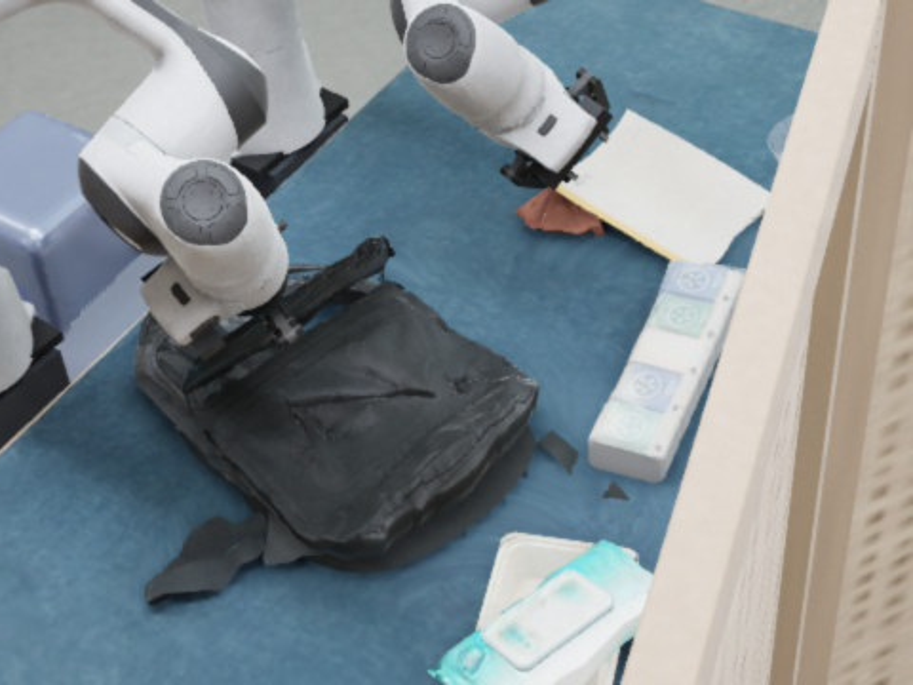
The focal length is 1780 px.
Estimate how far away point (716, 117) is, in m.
2.131
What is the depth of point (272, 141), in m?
2.158
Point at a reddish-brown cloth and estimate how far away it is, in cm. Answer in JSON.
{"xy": [550, 202], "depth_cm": 203.4}
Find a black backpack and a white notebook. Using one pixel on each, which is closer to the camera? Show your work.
Black backpack: pixel (392, 406), depth ≈ 179.6 cm
White notebook: pixel (628, 181), depth ≈ 203.0 cm
Depths: 179.6 < 203.0
Answer: black backpack
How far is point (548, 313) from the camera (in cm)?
192.8
